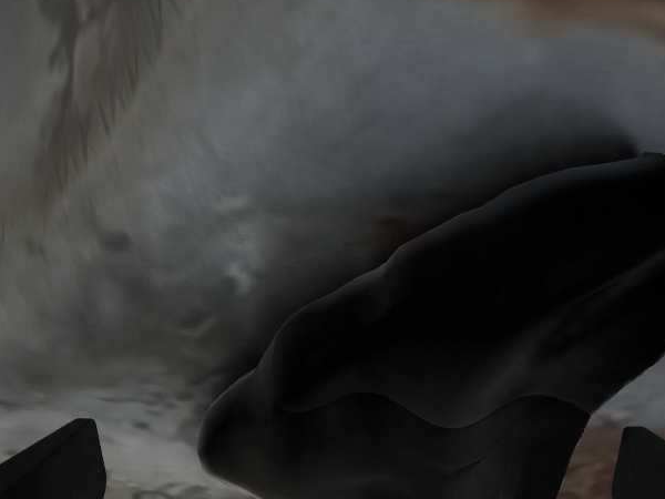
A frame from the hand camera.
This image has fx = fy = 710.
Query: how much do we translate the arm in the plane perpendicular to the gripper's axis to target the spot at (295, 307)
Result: Move 0.010 m to the left and 0.021 m up.
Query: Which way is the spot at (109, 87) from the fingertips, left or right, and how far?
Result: Maybe 0.035 m to the left.
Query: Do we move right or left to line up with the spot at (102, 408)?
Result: It's left for the spot at (102, 408).
